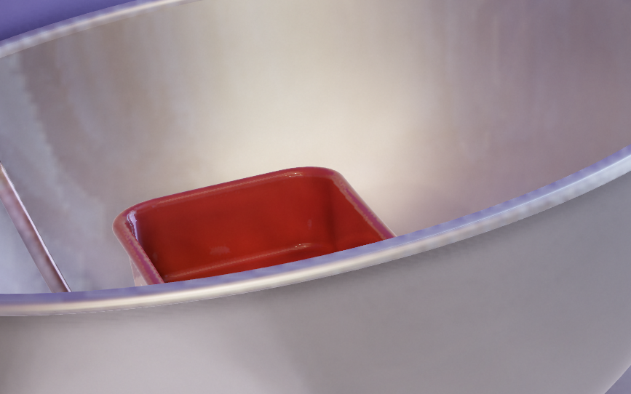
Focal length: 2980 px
In this image, the depth of pixel x=364, y=275 is roughly 494 millimeters.
The z-distance from the camera to pixel x=224, y=259 is 628 millimeters.
The camera sees pixel x=277, y=219 at a depth of 628 millimeters.
Along the camera's viewing axis, pixel x=497, y=344 is 512 millimeters out.
